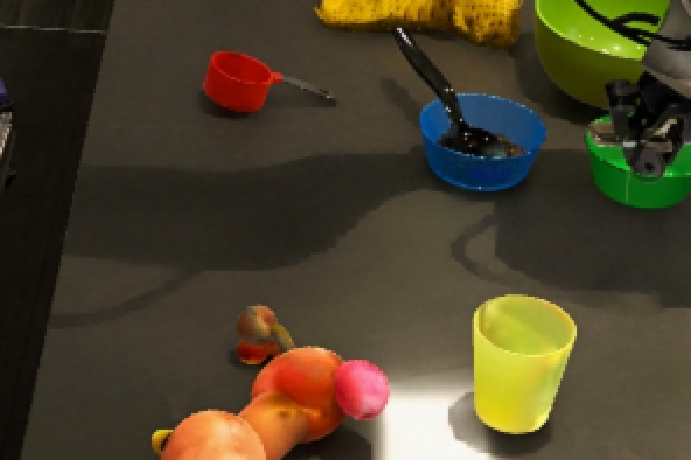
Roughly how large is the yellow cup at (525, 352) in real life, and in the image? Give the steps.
Physical span ≈ 10.3 cm
Edge pixels: (525, 296), (525, 431)
Span in pixels = 431 - 296 = 135 px
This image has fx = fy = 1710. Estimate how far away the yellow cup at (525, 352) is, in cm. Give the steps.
Depth = focal length * physical span / span in pixels = 1710 * 10.3 / 135 = 130.5 cm
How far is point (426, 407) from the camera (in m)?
1.32
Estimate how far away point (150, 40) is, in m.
1.75
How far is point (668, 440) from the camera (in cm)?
131.8
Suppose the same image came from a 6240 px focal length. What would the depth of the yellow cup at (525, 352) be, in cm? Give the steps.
Depth = focal length * physical span / span in pixels = 6240 * 10.3 / 135 = 476.1 cm
